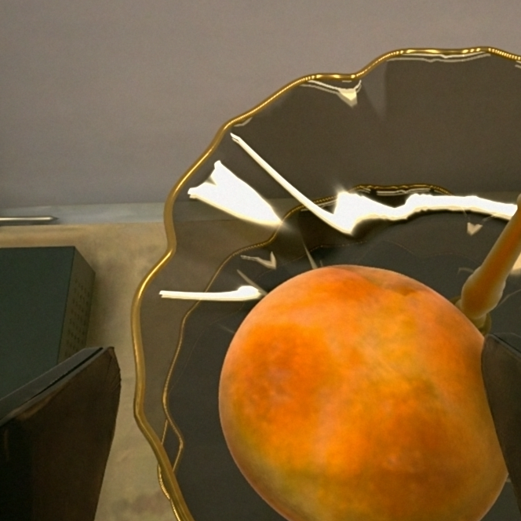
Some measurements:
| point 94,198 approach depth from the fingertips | 28 centimeters |
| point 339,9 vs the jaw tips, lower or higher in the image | higher |
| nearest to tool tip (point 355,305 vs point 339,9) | point 355,305 |
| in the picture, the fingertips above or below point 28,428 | above |
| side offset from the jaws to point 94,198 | left by 15 centimeters |
